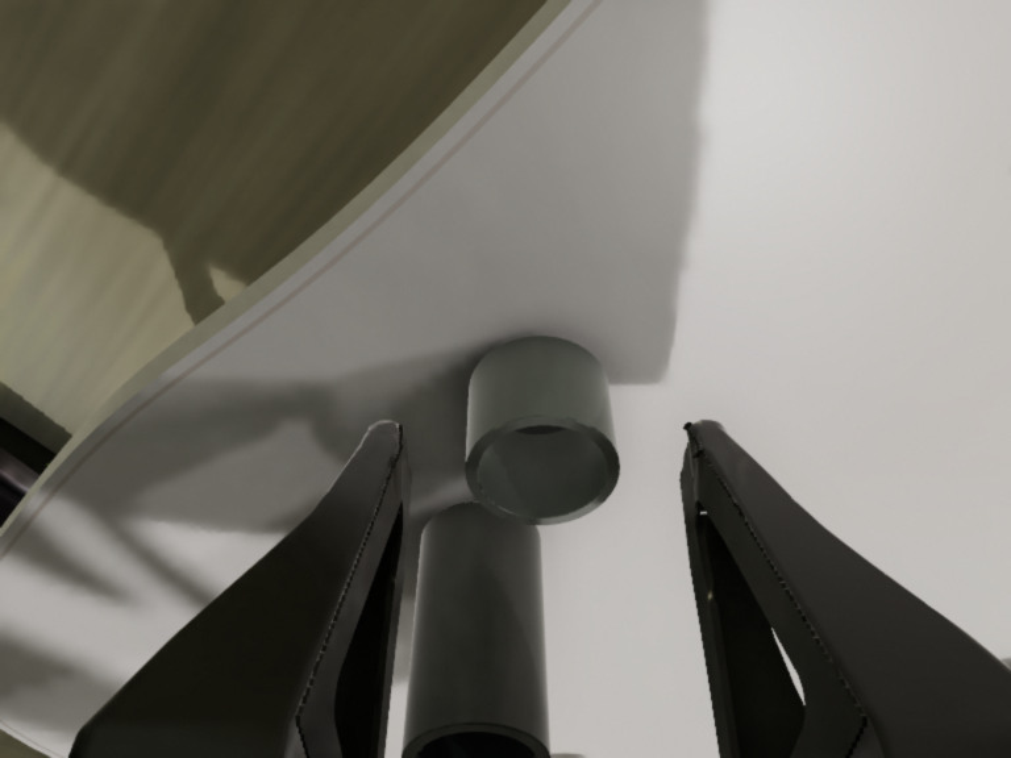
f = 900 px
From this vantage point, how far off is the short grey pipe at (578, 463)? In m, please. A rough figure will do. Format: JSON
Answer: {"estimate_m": 0.16}
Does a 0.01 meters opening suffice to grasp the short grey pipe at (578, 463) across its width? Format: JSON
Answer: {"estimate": false}
